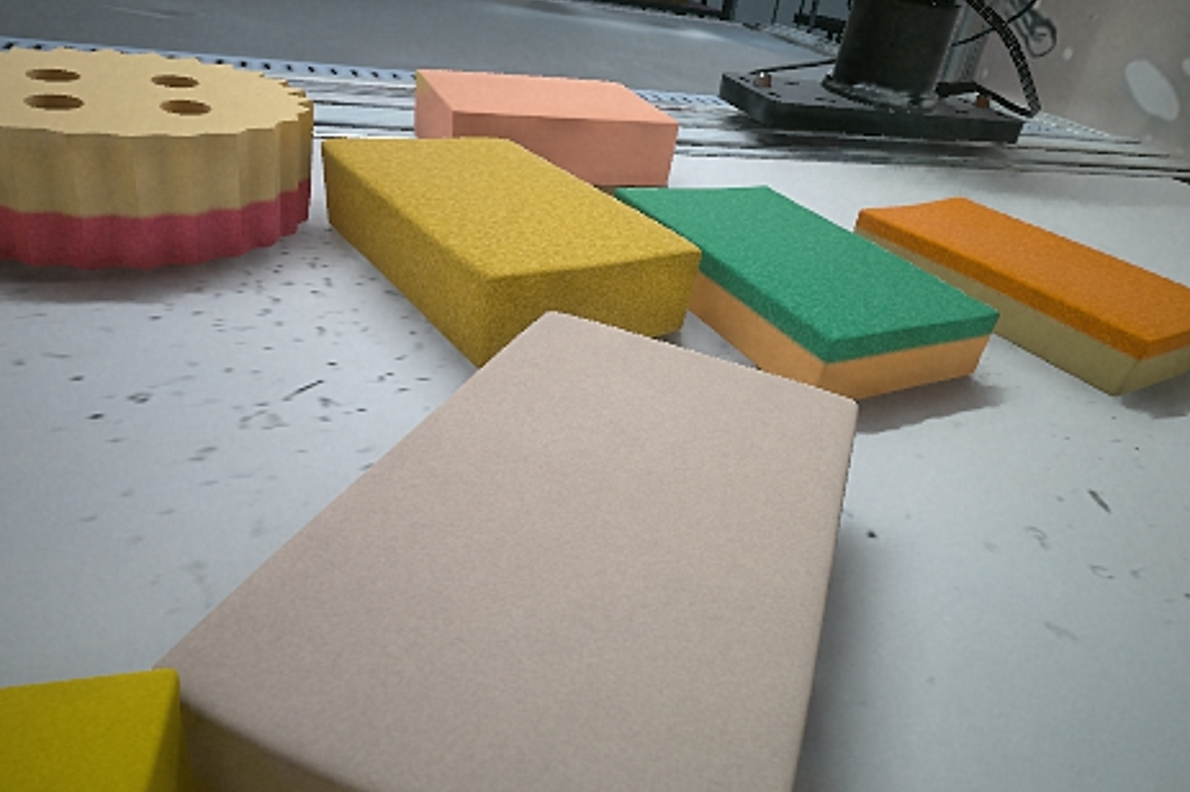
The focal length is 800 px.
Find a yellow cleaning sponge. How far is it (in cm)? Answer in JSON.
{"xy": [577, 248], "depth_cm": 20.8}
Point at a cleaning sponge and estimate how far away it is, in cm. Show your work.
Position in the image: (664, 657)
Endpoints: (260, 568), (817, 662)
Size in pixels = √((817 − 260)² + (662 − 568)²) = 565 px
True size ≈ 7.0 cm
Distance from the camera = focal length × true size / size in pixels = 800 × 7.0 / 565 = 9.9 cm
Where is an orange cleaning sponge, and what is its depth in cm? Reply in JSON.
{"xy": [1129, 348], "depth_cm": 23.9}
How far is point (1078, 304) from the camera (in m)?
0.250
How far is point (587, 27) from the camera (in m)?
0.825
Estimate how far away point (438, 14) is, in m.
0.735
